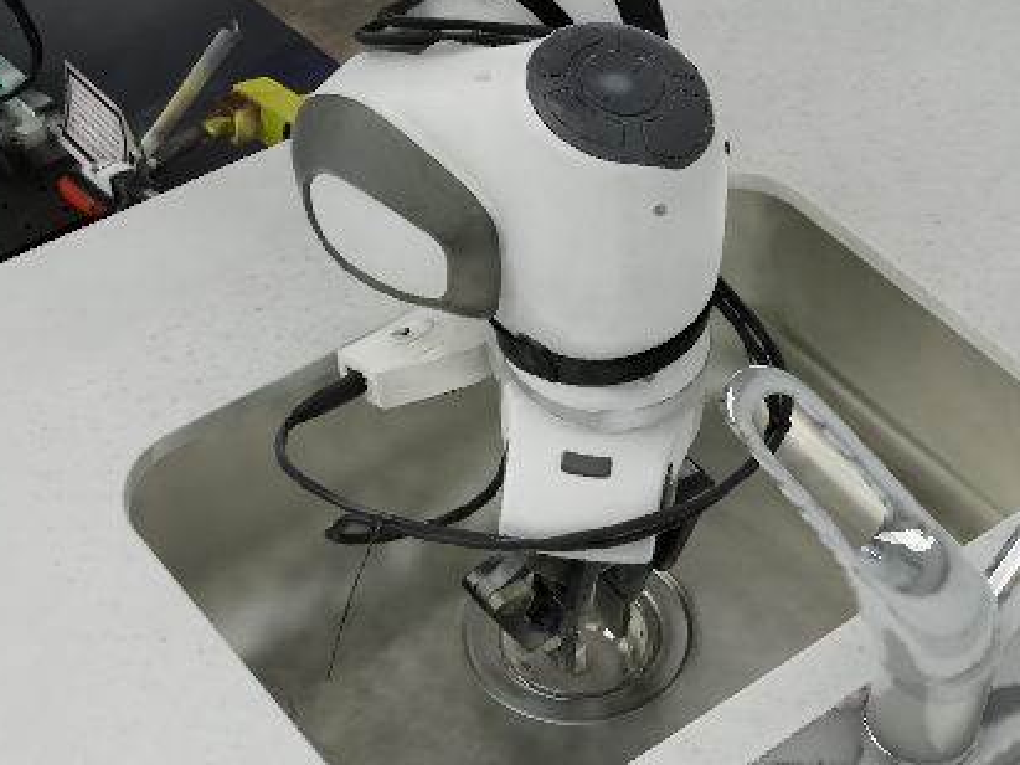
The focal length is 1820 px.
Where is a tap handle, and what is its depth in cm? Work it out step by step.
Position in the image: (924, 572)
Edge pixels: (773, 367), (965, 670)
Span in pixels = √((965 − 773)² + (670 − 367)²) = 359 px
Actual span ≈ 12.7 cm
Distance = focal length × actual span / span in pixels = 1820 × 12.7 / 359 = 64.4 cm
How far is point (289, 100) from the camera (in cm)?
111.6
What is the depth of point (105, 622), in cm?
74.6
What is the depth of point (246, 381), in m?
0.836
